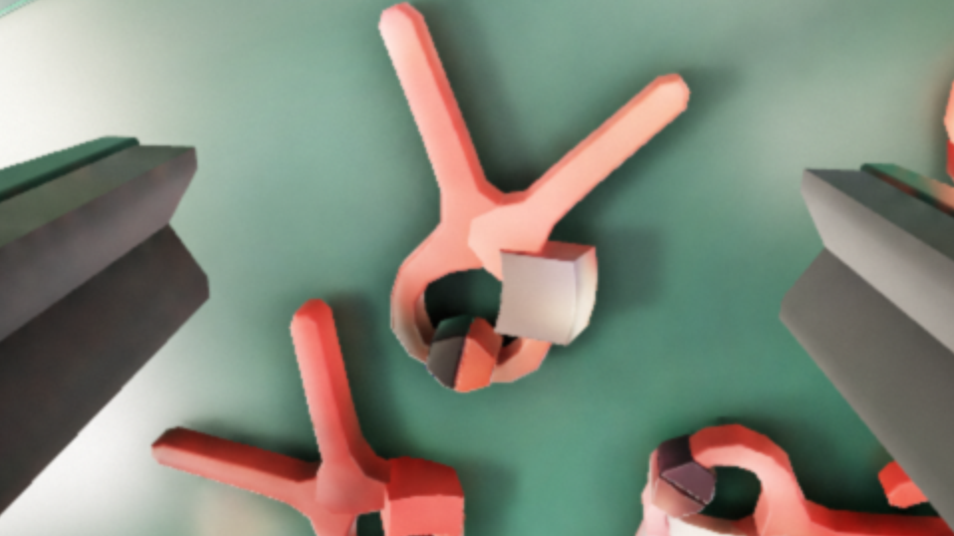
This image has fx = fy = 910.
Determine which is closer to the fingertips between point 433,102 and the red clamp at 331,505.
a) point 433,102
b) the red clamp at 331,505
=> a
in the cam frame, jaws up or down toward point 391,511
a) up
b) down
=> b
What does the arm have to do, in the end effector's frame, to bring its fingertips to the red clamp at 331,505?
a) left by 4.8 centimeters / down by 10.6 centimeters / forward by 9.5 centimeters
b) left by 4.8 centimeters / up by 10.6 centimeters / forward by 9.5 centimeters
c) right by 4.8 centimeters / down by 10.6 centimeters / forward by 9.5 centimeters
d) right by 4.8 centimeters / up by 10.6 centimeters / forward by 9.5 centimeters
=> a
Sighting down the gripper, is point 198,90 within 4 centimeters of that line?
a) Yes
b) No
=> b
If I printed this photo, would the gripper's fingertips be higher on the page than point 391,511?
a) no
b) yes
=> b
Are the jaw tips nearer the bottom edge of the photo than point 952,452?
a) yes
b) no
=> b
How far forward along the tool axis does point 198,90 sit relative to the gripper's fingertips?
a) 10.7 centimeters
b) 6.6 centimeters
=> a
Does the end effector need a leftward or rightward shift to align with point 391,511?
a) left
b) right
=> a
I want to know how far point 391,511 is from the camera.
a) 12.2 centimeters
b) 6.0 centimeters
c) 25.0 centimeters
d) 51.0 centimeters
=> c
